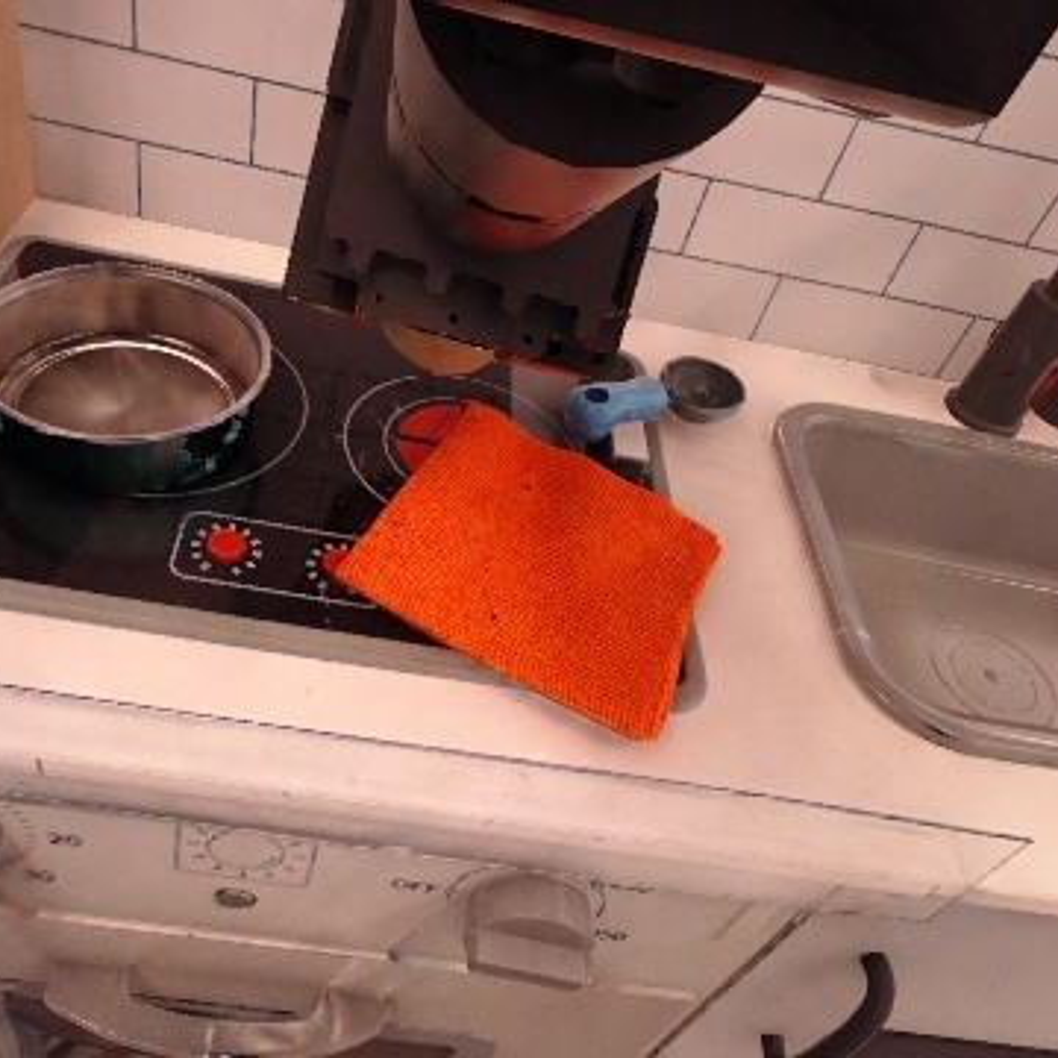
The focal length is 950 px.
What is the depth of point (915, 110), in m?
0.09
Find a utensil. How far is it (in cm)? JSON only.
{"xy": [703, 392], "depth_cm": 41.7}
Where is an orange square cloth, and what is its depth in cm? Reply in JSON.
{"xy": [562, 536], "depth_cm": 32.8}
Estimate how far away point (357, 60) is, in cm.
24.4
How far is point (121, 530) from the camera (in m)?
0.30
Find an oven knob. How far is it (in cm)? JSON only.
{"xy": [542, 912], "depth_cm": 28.7}
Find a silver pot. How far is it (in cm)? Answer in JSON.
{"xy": [119, 374], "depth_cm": 35.0}
